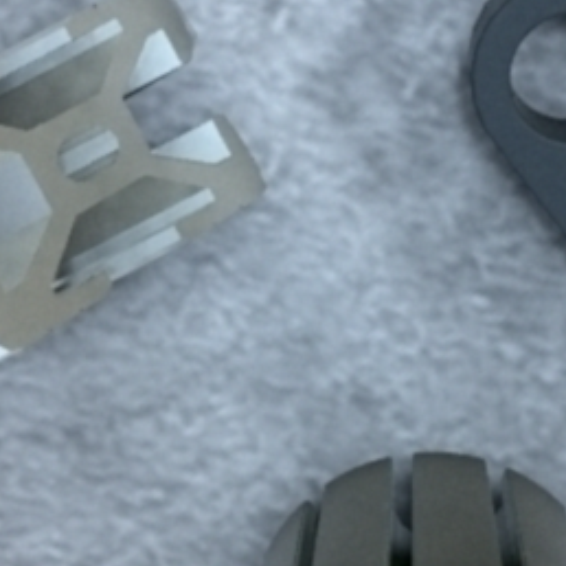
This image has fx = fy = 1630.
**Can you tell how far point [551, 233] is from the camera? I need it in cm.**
17.2

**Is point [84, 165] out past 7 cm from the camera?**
Yes.

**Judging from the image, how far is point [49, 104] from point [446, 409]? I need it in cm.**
5.3

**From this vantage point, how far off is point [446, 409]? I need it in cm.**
17.7

